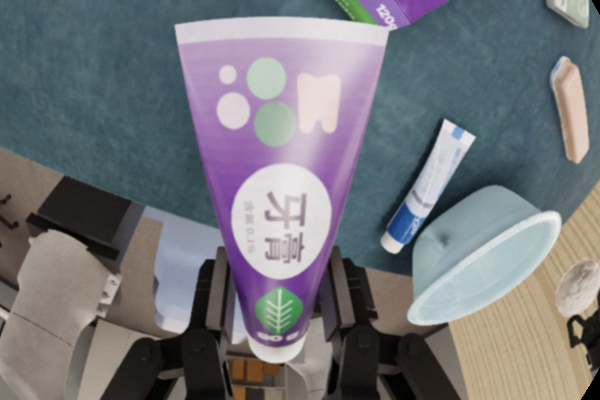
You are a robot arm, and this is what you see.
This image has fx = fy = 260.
How far does the light blue basin at (460, 264) sit to either side of the jaws in centimetres? A rough figure will do. Say it as you would aloud. Answer: right eighteen centimetres
would 2 centimetres of forward travel leave the gripper short of the light blue basin at (460, 264) Answer: yes
